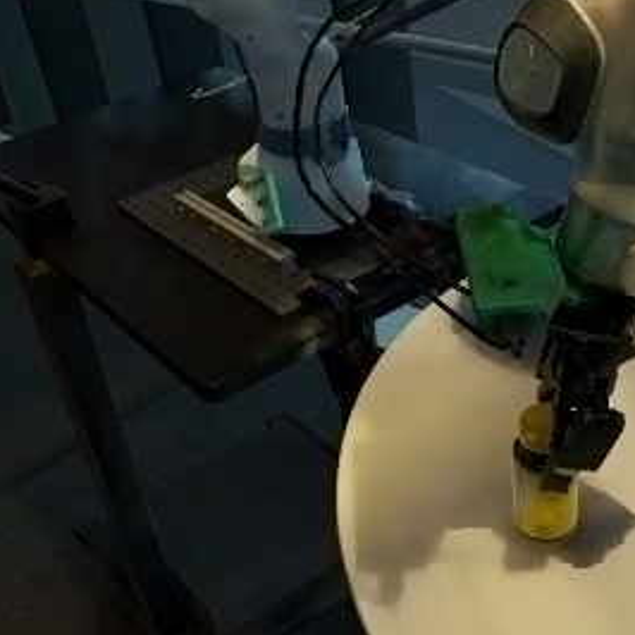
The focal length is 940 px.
The spot at 325,63 is at a depth of 1.2 m.
Relative to the camera, the spot at 72,333 sits at a depth of 1.5 m.
Checking the spot at 122,177 against the spot at 330,449, the farther from the camera turns out to be the spot at 330,449.
The spot at 588,163 is at a depth of 0.6 m.
The direct distance between the spot at 330,449 and the spot at 588,163 works out to 1.8 m.
The camera sees the spot at 96,528 at a depth of 2.2 m.
In camera coordinates, the spot at 177,325 has a depth of 1.2 m.
